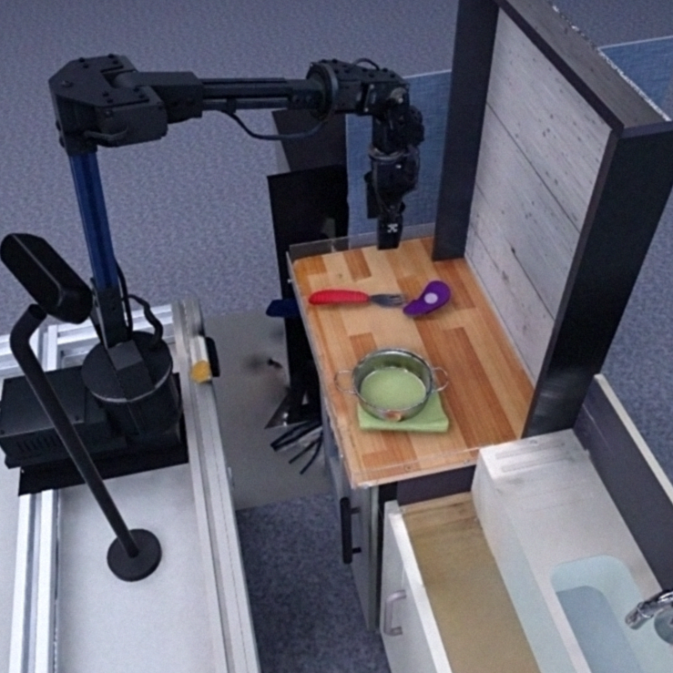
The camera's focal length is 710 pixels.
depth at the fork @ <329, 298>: 3.1 feet
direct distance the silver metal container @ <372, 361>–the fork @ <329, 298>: 0.5 feet
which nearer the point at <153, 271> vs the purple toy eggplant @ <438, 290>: the purple toy eggplant @ <438, 290>
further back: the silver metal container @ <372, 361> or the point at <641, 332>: the point at <641, 332>
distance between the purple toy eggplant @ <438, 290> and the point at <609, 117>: 1.4 feet
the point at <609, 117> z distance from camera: 1.7 feet
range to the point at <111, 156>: 7.1 feet
